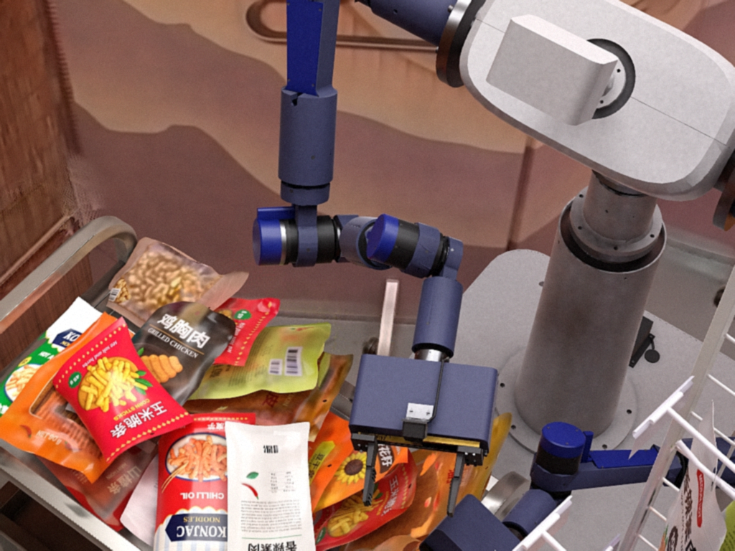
**Question:** At what distance from the camera does the point at column 155, row 288 appear? Measure in m.
**Answer:** 2.2 metres

**Question:** Find the distance between the point at column 405, row 5 and the red snack packet at column 127, row 398. Measure in m.
**Answer:** 0.7 metres

**Question:** When you look at this picture and think about how far things are from the camera, which would you say is nearer, the white wire rack at column 679, row 408 or the black chicken packet at column 171, row 328?
**Answer:** the white wire rack

